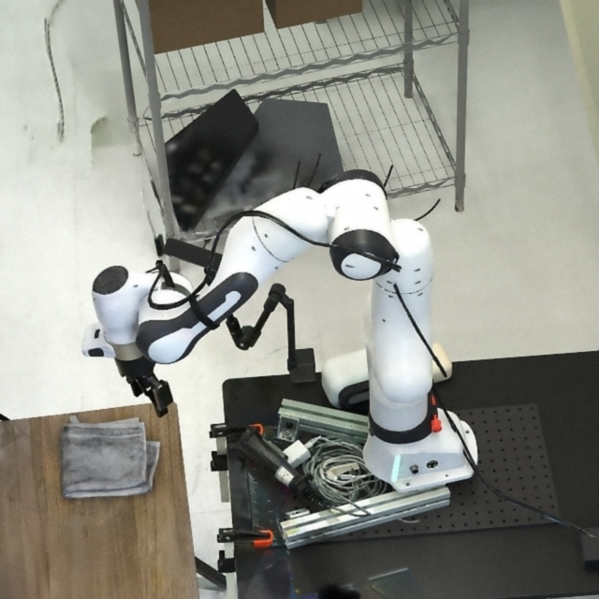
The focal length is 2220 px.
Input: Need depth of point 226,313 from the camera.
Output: 3.90m.
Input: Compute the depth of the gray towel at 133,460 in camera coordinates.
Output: 4.46m.
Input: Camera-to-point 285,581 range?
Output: 4.26m.
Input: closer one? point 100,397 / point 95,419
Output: Point 95,419.
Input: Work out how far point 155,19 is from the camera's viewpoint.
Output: 5.33m.
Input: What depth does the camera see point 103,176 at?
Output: 6.02m.
